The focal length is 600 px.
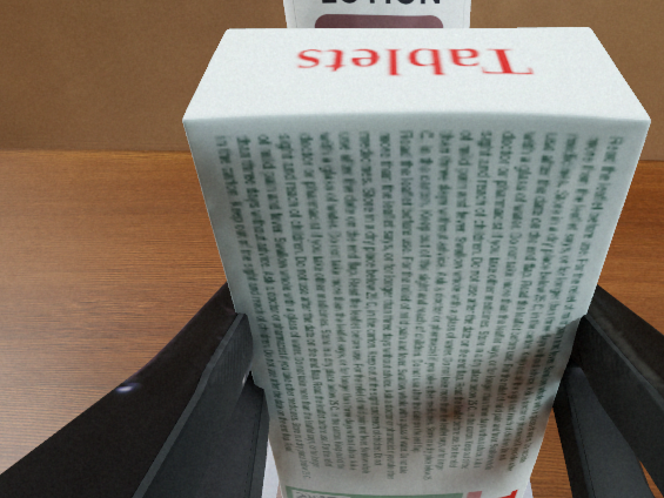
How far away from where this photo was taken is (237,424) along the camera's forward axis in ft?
0.32

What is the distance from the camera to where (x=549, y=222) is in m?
0.07

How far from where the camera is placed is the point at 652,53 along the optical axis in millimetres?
466

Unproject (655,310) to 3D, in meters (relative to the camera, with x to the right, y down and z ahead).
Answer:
(0.226, 0.043, 0.404)

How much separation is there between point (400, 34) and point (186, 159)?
21.71 inches

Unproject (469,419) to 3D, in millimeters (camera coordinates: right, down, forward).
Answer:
(23, 28, 100)

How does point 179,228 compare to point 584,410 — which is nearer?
point 584,410

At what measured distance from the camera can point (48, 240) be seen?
1.721ft

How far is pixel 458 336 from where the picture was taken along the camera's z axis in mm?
86

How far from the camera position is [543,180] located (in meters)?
0.07

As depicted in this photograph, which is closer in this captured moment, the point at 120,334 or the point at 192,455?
the point at 192,455

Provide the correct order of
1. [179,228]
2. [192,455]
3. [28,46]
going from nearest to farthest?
[192,455] → [179,228] → [28,46]

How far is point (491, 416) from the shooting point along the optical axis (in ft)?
0.33

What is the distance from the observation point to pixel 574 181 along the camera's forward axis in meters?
0.07

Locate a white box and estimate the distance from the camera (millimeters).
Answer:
(409, 148), 65 millimeters

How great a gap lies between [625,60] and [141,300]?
0.43 metres

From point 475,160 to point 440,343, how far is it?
0.03 metres

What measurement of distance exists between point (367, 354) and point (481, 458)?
3.7 cm
